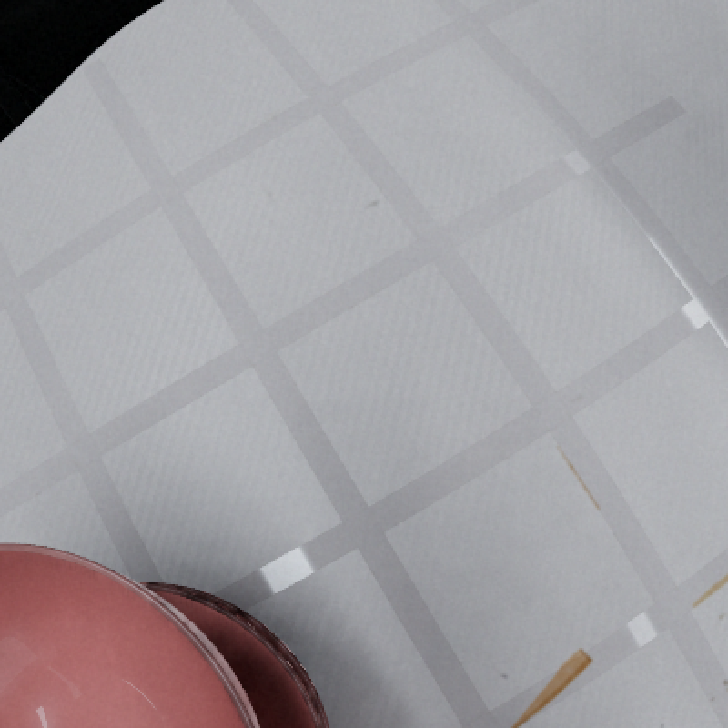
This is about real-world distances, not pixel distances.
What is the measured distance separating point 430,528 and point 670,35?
29.2cm

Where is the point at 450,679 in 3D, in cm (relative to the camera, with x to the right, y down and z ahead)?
(3.5, 12.0, 25.0)

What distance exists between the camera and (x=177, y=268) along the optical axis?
1.003ft

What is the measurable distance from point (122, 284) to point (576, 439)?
20.9 centimetres

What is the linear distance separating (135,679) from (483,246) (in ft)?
0.723

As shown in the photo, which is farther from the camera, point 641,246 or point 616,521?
point 641,246

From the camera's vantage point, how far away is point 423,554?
26.5cm

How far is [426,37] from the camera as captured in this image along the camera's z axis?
1.111ft

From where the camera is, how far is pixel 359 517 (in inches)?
10.63

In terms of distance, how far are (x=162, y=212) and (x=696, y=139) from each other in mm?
264

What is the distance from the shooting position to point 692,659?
24.6 cm

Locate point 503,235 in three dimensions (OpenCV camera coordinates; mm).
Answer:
(62, -56, 303)

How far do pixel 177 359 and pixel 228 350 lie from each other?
0.023 m

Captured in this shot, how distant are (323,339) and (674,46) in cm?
25.3

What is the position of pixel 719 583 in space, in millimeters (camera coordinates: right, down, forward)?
(148, 87, 254)

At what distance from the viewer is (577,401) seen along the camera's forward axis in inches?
11.00

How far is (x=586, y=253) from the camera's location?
298 millimetres

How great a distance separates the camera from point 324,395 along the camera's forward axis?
28.5 cm

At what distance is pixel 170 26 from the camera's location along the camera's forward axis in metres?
0.352
